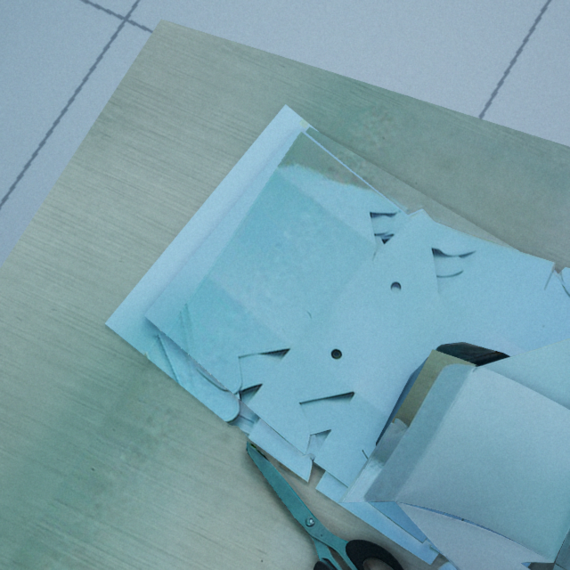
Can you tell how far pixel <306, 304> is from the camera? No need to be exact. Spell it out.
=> One hundred ninety-seven centimetres.
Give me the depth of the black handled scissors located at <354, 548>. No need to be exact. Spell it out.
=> One hundred eighty-eight centimetres.
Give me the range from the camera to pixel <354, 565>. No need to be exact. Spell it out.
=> One hundred eighty-seven centimetres.
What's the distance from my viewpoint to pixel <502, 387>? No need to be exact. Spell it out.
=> One hundred eighty-three centimetres.
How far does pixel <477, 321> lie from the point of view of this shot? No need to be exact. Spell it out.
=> One hundred ninety-six centimetres.
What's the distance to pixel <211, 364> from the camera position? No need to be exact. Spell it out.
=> One hundred ninety-six centimetres.
